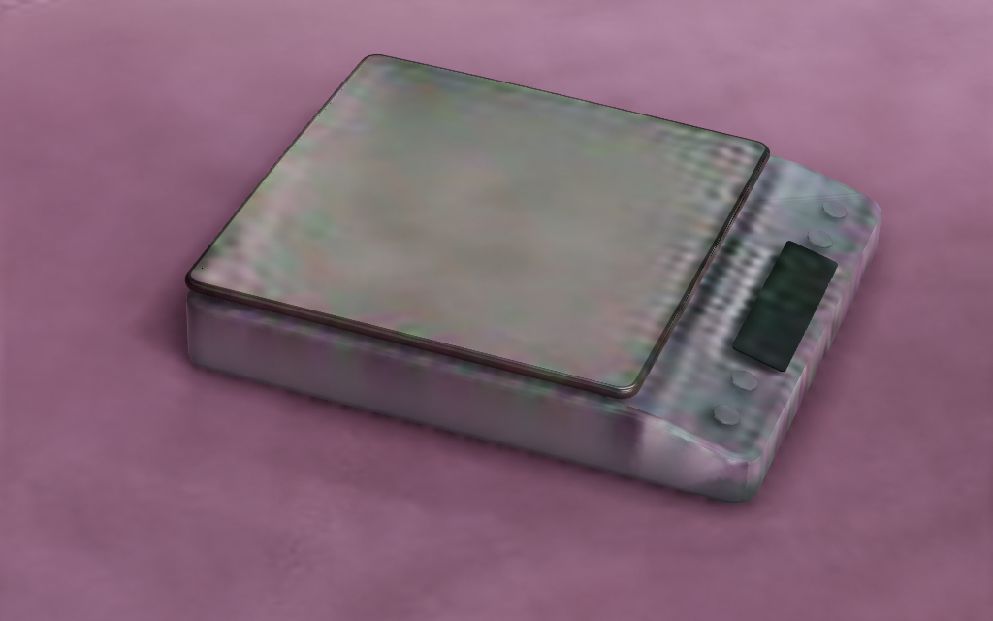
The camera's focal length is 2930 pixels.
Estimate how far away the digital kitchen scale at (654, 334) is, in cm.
60.9
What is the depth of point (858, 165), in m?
0.668
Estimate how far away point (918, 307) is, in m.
0.623
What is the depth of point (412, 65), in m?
0.660
